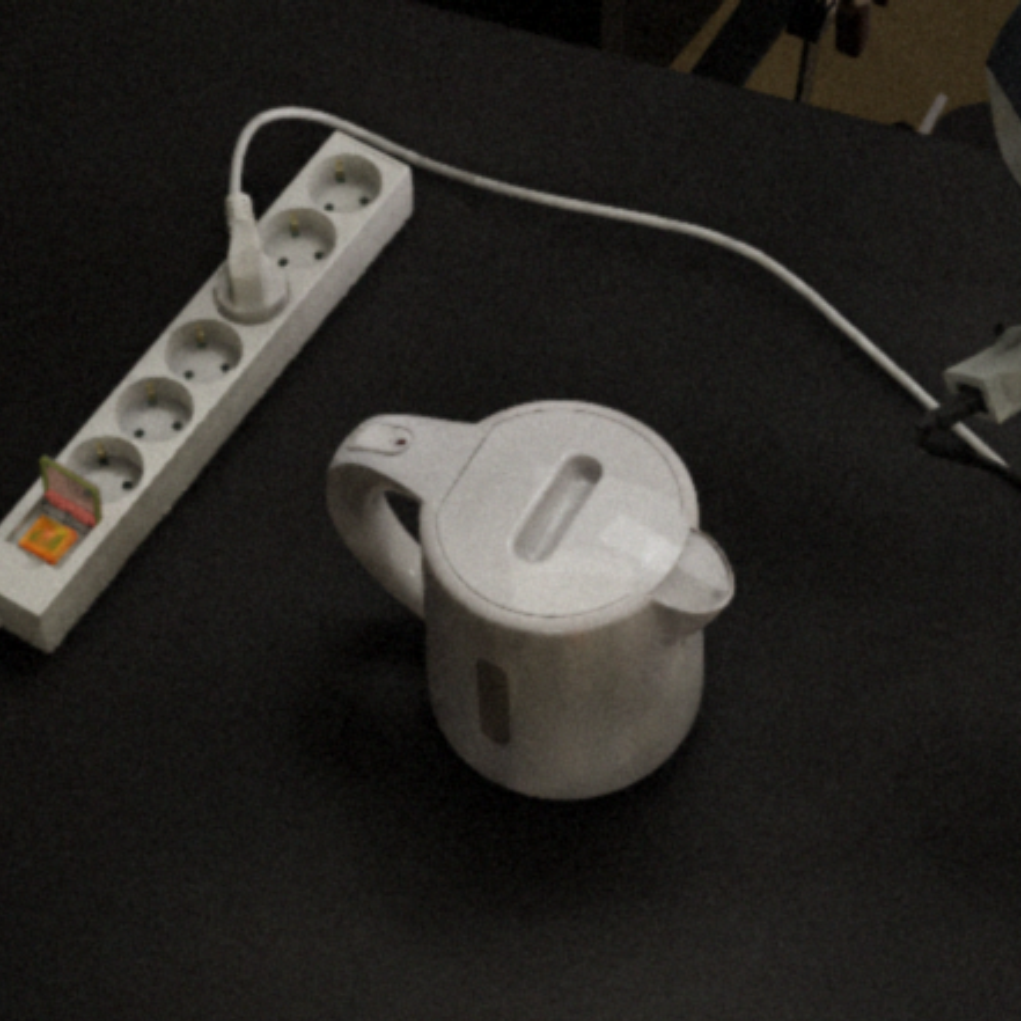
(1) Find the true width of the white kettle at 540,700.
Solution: roughly 0.14 metres
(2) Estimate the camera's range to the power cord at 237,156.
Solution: 1.54 metres, roughly.
